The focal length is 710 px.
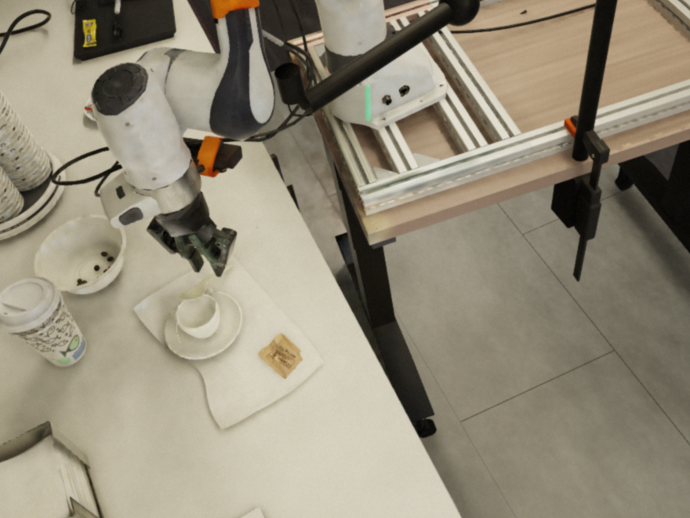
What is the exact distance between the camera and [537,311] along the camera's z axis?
6.607ft

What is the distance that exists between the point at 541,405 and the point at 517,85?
0.869 m

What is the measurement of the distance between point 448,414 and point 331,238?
706 millimetres

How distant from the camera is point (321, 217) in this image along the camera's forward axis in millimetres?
2345

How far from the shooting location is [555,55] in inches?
55.47

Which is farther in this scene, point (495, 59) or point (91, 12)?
point (91, 12)

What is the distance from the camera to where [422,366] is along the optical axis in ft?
6.424

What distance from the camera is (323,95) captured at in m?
0.695

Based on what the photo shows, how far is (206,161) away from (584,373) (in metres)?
1.306

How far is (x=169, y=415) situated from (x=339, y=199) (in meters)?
0.690

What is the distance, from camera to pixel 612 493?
1.685 meters

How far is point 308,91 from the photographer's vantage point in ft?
2.279

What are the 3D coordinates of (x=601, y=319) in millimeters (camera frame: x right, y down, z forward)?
(706, 167, 1971)

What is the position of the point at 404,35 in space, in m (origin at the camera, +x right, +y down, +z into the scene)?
(0.061, -0.226, 0.728)

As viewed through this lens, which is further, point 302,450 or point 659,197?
point 659,197

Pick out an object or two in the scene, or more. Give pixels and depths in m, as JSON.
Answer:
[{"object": "brown sugar packet", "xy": [286, 362], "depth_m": 1.019}, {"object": "small white cup", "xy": [206, 317], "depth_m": 1.079}, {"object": "white bowl", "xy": [89, 234], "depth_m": 1.204}]

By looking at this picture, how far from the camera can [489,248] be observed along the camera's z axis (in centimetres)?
217.2

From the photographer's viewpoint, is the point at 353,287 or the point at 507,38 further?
the point at 353,287
